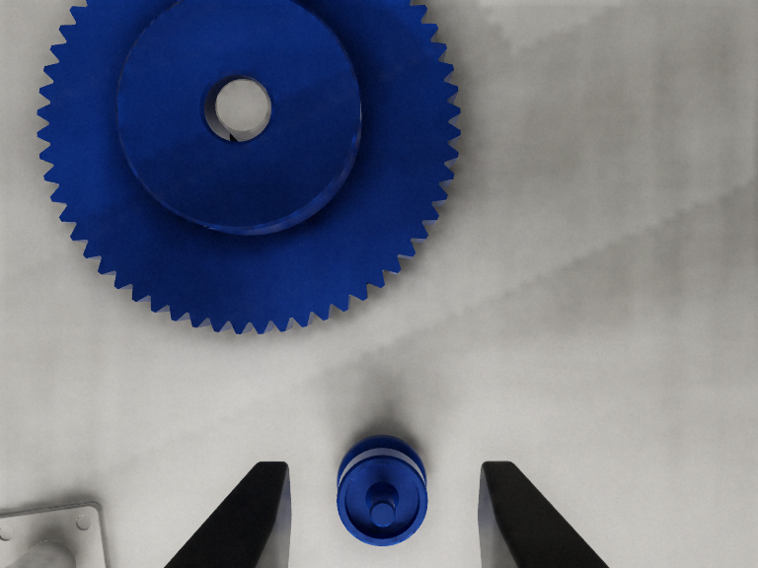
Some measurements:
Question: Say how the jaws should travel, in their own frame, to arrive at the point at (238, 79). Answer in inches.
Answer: The gripper should go 0.8 in to the left, 1.9 in up and 1.1 in forward.

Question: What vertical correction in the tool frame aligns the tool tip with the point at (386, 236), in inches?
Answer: The gripper should go 1.1 in up.

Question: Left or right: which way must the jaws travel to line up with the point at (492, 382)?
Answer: Should be right.

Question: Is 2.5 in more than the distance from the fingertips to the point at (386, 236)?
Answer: yes

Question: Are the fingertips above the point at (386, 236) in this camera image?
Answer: No.

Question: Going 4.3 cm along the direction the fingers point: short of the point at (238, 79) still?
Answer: no

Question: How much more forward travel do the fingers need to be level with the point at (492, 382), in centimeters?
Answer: Still 2.4 cm.

